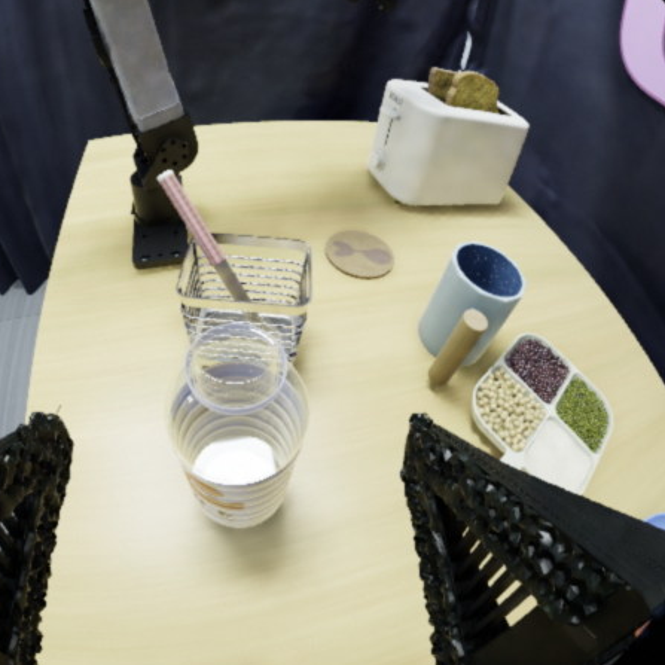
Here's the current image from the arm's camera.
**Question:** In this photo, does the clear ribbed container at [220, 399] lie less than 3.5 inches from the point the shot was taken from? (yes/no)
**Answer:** no

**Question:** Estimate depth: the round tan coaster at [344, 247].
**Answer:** Approximately 19.9 inches.

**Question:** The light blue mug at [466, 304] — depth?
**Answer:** Roughly 14.2 inches.

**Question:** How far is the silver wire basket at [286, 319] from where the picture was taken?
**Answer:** About 16.4 inches.

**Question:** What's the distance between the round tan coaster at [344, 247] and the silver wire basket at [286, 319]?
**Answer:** About 5.7 inches apart.

